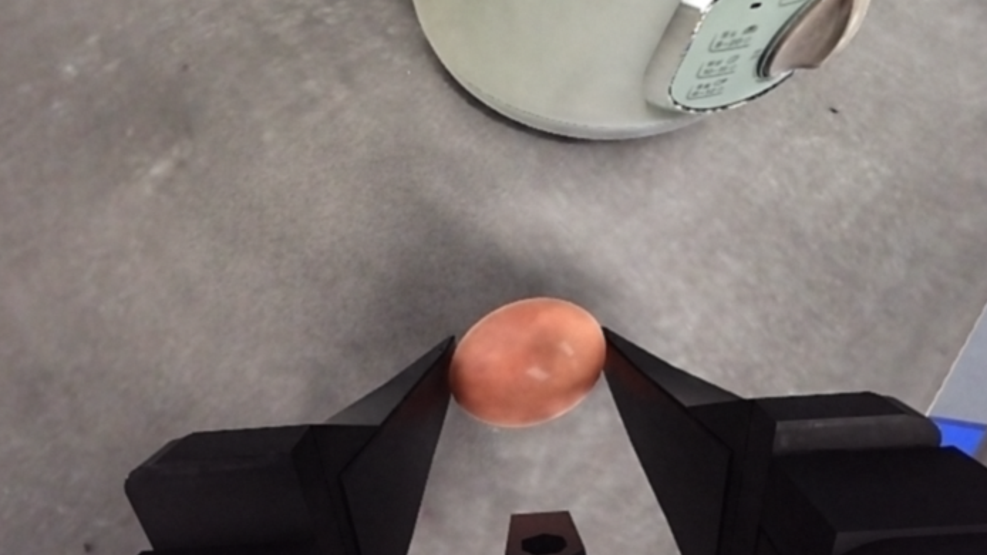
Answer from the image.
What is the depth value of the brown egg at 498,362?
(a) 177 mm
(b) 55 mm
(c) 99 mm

c

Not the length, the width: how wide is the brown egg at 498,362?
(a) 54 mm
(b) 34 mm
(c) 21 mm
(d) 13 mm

a

